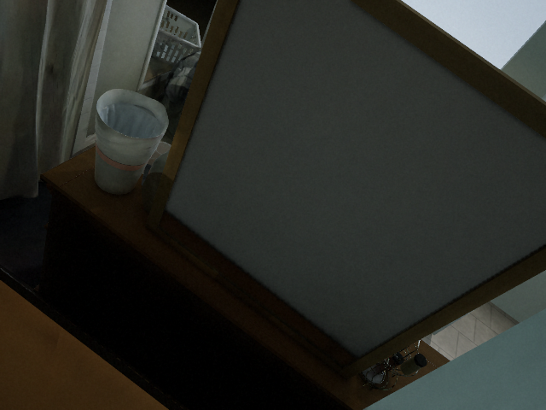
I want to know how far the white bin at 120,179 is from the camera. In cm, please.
148
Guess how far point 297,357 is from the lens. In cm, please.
144
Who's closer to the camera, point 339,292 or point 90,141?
point 339,292
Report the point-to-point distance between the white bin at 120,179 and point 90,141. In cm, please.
152
